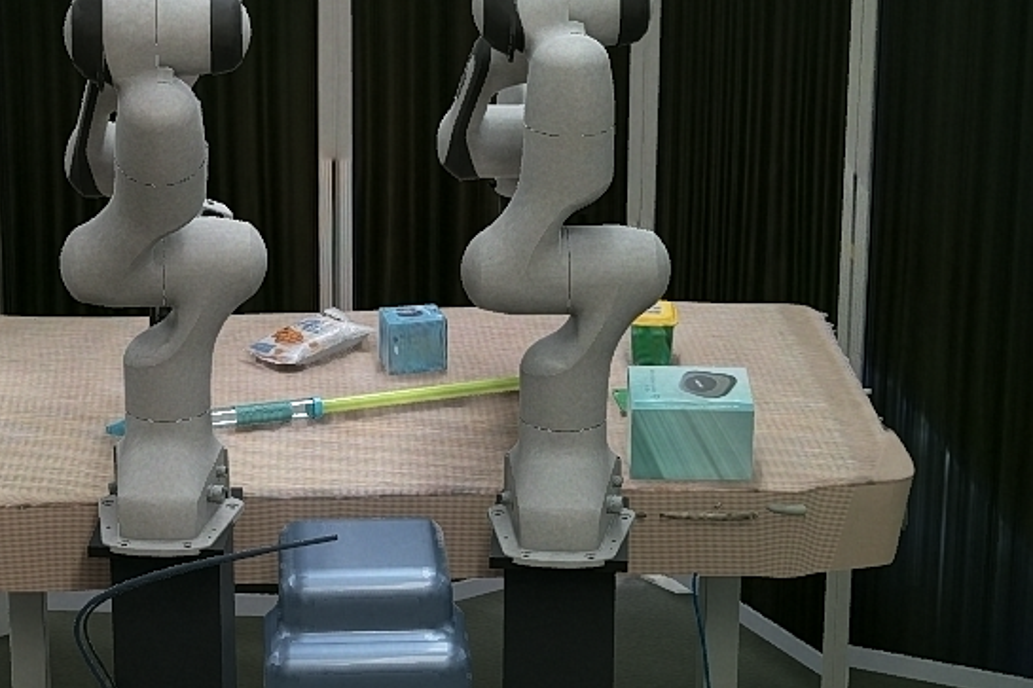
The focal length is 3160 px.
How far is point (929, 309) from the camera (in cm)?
487.8
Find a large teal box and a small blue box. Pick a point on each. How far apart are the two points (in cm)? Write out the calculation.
Large teal box: pixel (683, 436), depth ≈ 412.5 cm
Small blue box: pixel (400, 347), depth ≈ 451.7 cm
Difference across the image ≈ 37.9 cm
Depth difference = 451.7 − 412.5 = 39.2 cm
Total distance = √(difference across the image² + depth difference²) = √(37.9² + 39.2²) = 54.5 cm
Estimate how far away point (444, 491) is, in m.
4.130
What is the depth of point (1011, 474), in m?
4.909
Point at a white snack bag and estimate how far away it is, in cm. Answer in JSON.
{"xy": [296, 338], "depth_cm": 458.6}
